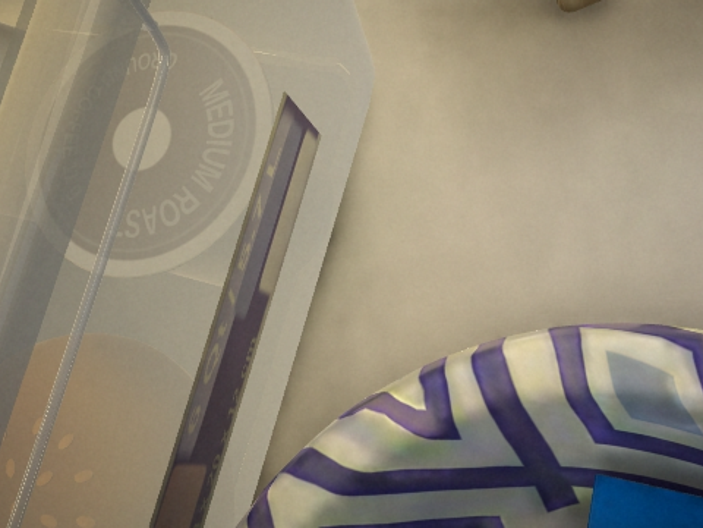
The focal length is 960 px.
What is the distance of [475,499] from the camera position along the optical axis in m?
0.16

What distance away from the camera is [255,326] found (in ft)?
0.55

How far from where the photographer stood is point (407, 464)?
15.2cm

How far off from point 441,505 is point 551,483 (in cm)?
1.9

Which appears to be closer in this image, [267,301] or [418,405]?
[418,405]

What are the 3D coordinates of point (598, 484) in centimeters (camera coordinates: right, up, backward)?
(3.9, -3.5, -15.1)

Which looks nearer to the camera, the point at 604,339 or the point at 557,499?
the point at 604,339

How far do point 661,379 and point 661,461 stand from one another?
2.3cm

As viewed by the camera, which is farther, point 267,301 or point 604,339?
point 267,301

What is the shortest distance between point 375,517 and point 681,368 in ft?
0.18

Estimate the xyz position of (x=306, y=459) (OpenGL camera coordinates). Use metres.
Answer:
(-0.007, -0.031, -0.154)

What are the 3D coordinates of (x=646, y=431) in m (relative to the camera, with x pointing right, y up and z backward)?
(0.045, -0.026, -0.147)

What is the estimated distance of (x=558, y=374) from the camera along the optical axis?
0.14 m

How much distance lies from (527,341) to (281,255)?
0.05m

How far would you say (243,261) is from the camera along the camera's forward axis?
15.6 cm

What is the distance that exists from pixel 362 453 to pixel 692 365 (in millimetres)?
51

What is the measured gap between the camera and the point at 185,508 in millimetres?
157

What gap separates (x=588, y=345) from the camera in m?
0.14

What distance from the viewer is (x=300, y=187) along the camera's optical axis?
17.2 centimetres

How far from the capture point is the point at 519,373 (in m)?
0.14

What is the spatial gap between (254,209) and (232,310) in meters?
0.02
